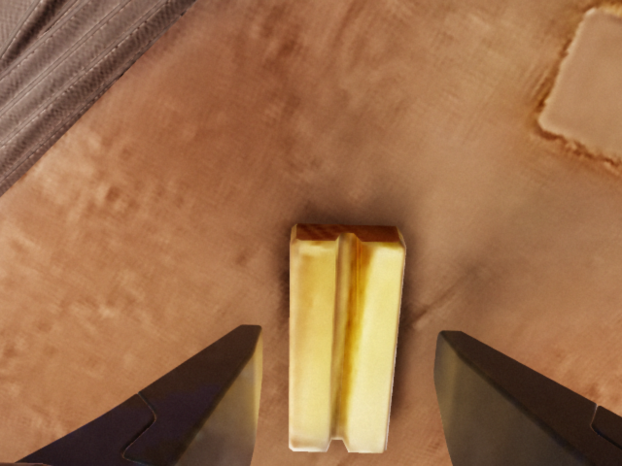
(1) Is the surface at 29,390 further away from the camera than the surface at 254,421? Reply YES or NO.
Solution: YES
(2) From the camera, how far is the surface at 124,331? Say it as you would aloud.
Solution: Twelve centimetres
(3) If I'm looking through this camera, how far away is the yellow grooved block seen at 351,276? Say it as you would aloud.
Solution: Eleven centimetres
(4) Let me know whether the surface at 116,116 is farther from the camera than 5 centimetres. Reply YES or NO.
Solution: YES
